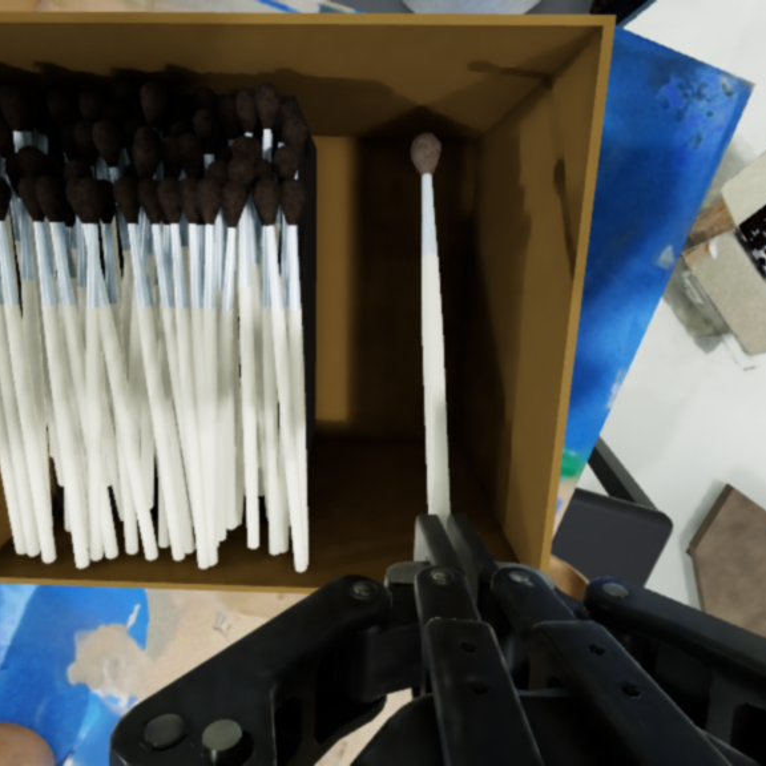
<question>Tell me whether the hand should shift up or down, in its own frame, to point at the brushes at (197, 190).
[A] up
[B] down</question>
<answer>A</answer>
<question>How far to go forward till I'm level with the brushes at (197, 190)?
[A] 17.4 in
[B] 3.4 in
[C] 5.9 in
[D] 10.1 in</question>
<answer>B</answer>
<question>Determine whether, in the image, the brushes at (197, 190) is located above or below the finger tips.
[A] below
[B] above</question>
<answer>B</answer>
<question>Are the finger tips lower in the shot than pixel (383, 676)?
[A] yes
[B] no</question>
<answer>B</answer>
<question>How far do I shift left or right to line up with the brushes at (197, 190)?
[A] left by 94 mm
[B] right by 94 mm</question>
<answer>A</answer>
